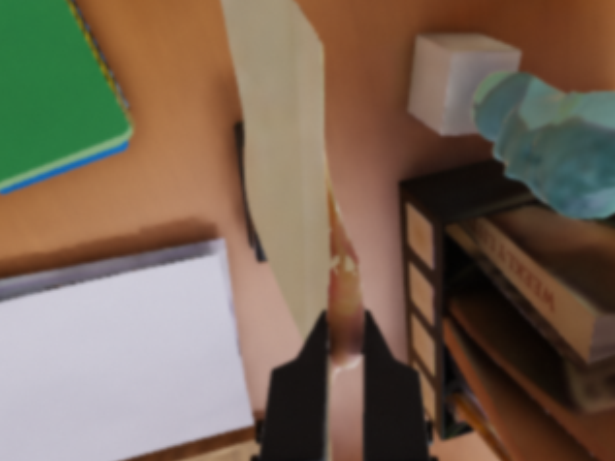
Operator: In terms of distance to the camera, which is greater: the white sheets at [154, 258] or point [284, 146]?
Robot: The white sheets at [154, 258]
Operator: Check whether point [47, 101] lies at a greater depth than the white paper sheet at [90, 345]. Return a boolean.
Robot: False
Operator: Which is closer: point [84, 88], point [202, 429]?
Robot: Point [84, 88]
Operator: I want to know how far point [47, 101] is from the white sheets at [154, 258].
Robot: 16cm
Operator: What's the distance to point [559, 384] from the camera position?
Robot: 43cm
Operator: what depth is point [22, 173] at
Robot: 45cm
